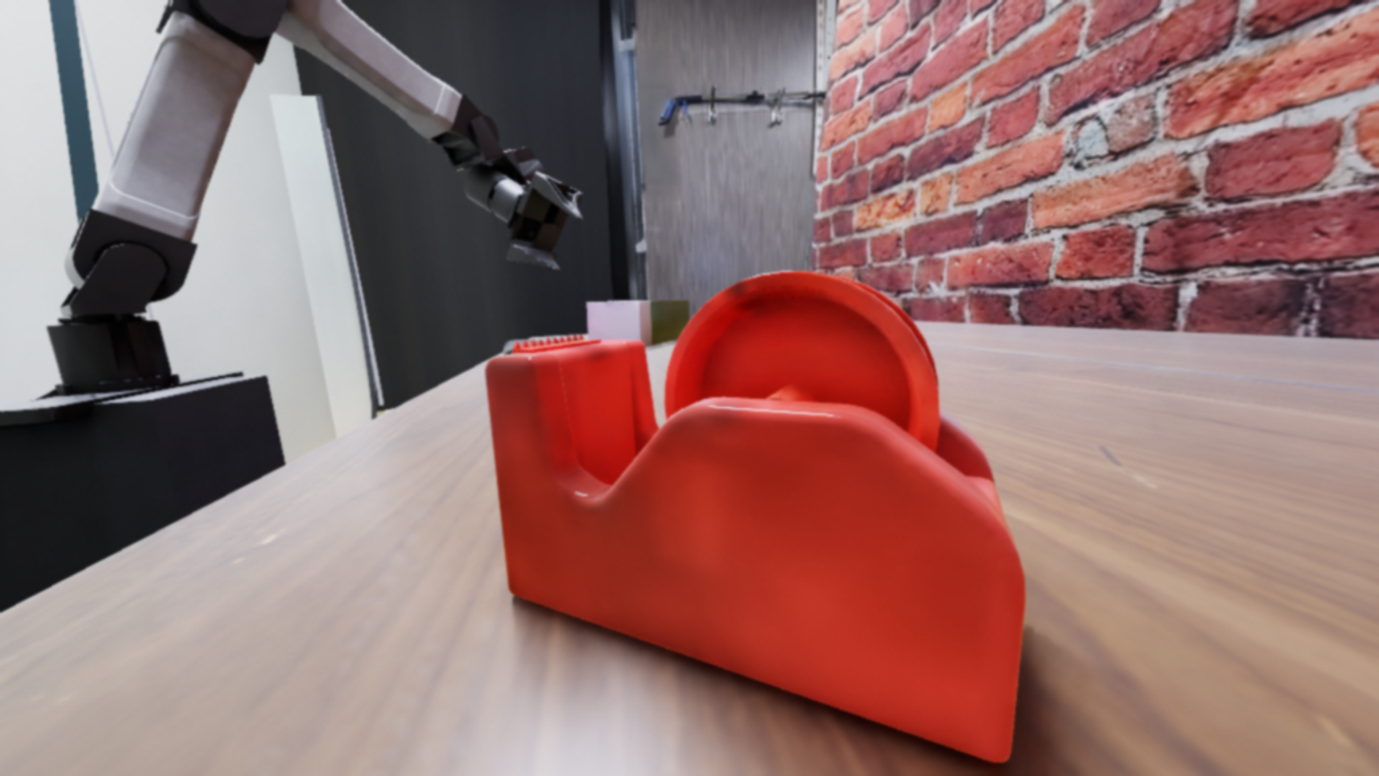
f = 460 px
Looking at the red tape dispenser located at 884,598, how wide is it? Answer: 7.8 centimetres
